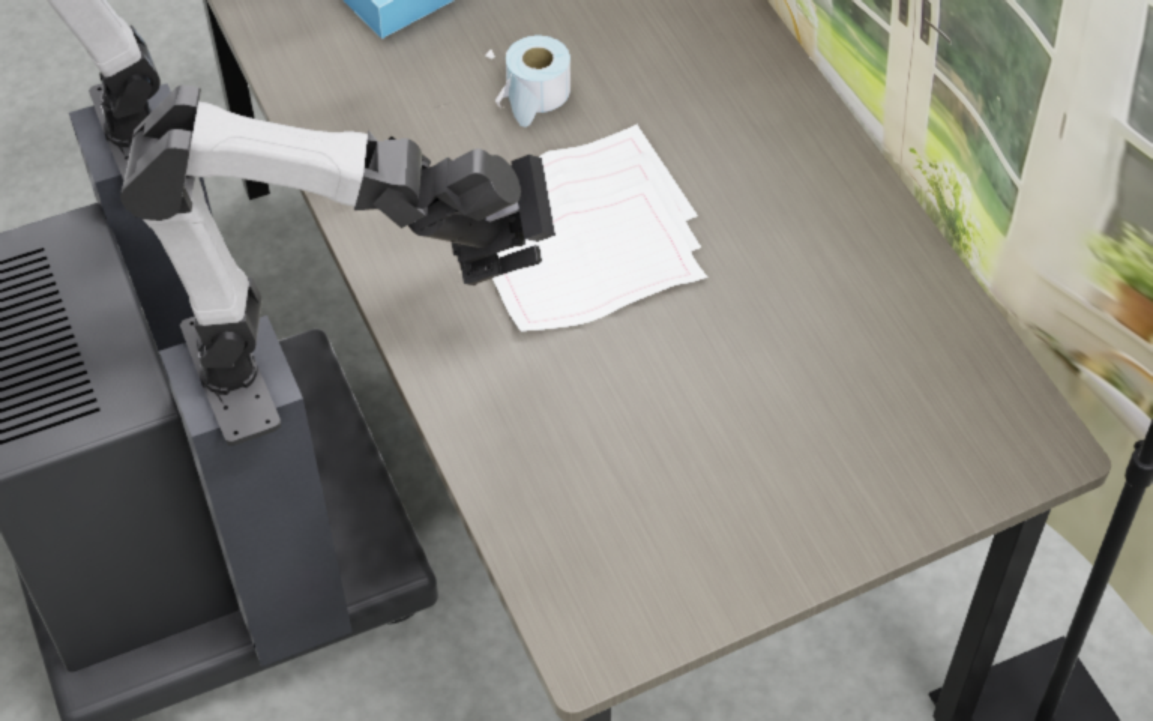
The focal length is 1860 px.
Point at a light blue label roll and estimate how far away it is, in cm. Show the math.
Pixel: (529, 68)
Opposite edges: (538, 36), (538, 112)
Size in pixels = 112 - 36 = 76 px
Real size ≈ 10.5 cm
Depth = focal length · real size / size in pixels = 1860 · 10.5 / 76 = 257.0 cm
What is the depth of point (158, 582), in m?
2.618
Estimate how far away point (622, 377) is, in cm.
228.0
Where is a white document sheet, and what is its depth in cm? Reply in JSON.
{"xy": [601, 150], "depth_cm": 250.0}
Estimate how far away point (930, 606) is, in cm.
292.9
